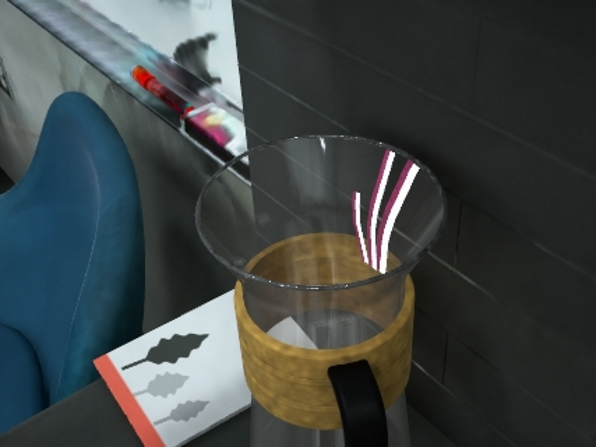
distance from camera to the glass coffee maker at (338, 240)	0.425 meters
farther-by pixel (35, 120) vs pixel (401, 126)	1.337 meters
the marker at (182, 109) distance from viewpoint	0.893 meters
